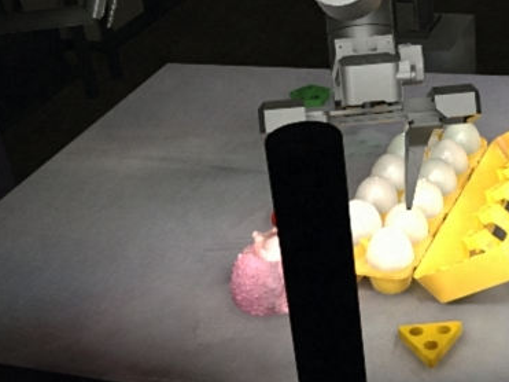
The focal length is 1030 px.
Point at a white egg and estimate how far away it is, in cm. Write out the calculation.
Position in the image: (382, 248)
Endpoints: (367, 248), (412, 248)
Size in pixels = 412 − 367 = 45 px
True size ≈ 3.9 cm
Distance = focal length × true size ÷ size in pixels = 1030 × 3.9 ÷ 45 = 89.3 cm
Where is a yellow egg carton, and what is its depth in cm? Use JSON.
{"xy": [472, 271], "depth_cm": 84.1}
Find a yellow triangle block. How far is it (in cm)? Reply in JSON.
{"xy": [436, 344], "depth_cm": 82.1}
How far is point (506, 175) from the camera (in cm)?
97.5
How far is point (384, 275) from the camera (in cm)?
87.4
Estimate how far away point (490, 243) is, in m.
0.871
